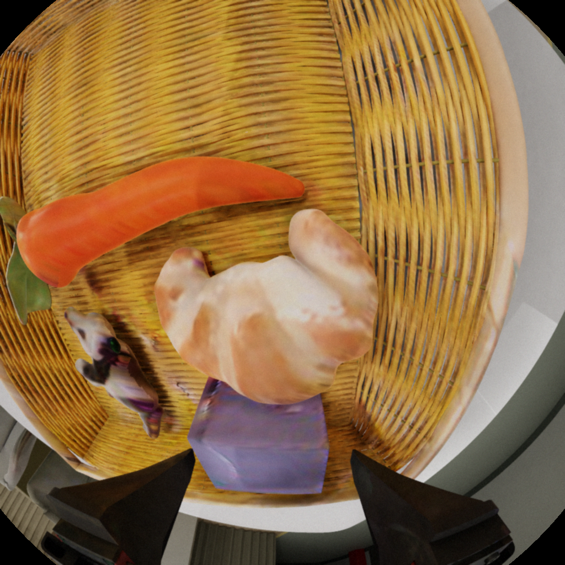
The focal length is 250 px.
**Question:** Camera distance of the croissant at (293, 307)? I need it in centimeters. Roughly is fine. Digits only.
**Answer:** 9

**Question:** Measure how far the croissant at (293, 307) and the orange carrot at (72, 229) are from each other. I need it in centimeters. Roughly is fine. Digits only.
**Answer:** 10

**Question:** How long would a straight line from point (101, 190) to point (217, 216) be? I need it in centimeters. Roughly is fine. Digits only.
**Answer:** 6

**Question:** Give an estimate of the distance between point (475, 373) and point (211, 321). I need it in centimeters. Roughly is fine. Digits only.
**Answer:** 11

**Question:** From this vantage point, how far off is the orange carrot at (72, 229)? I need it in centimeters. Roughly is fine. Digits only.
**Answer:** 8

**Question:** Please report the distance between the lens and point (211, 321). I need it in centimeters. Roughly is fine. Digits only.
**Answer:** 10

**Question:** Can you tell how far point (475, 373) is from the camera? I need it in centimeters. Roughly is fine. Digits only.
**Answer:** 8

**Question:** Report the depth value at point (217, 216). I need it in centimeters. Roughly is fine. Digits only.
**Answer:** 12

